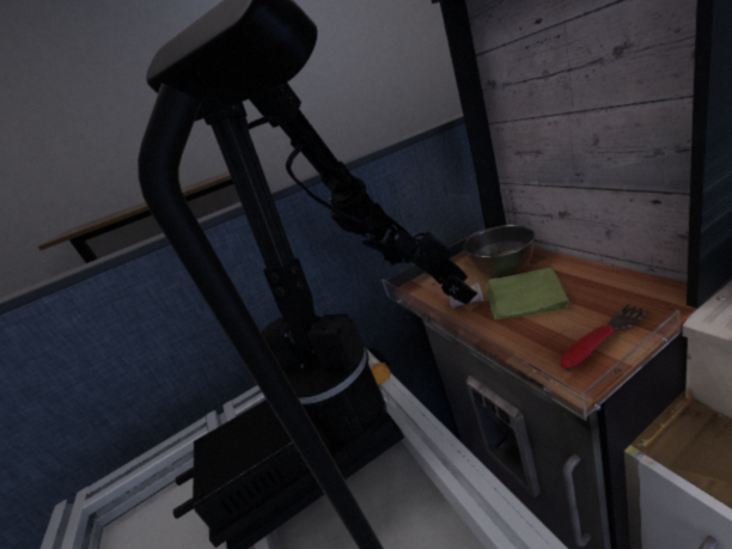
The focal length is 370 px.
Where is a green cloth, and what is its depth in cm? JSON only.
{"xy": [529, 285], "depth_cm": 56.6}
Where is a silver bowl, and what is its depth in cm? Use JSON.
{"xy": [490, 250], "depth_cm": 70.1}
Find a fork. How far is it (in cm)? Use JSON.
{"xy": [599, 336], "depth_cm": 41.9}
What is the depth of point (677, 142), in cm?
41.0
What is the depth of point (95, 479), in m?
0.591
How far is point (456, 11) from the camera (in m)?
0.556
